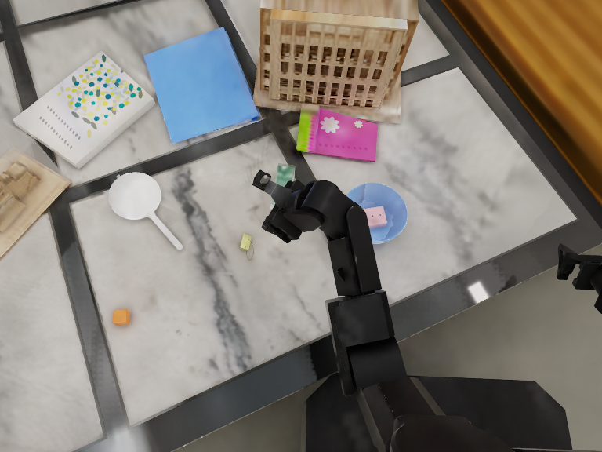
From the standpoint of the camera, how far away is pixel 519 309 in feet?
4.651

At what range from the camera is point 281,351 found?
968 mm

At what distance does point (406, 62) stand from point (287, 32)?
1.460 ft

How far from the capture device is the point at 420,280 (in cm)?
104.9

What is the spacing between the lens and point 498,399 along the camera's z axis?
1.073 metres

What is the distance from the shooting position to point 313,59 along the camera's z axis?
108.6 centimetres

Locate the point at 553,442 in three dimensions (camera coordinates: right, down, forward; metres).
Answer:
(0.572, 0.490, 1.041)

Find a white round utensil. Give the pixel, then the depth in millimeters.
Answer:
(133, 204), 1085 millimeters

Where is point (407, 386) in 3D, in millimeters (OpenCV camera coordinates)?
(141, 212, 606)

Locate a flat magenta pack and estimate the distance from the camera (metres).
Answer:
[315, 125], 1.188 metres

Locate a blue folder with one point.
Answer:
(185, 73)

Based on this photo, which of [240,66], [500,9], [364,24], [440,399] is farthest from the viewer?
[500,9]

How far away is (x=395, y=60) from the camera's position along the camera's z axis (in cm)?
107.7

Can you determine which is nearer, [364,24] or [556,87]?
[364,24]

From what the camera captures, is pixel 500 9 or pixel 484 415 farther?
pixel 500 9

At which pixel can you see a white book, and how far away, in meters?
[86, 119], 1.152 meters

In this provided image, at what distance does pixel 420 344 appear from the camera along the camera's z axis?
1358 millimetres

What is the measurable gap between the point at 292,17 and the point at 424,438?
864 millimetres

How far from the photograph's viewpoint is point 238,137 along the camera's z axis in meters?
1.182

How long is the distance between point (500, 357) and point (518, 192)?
0.513 meters

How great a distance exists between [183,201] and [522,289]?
106.9 cm
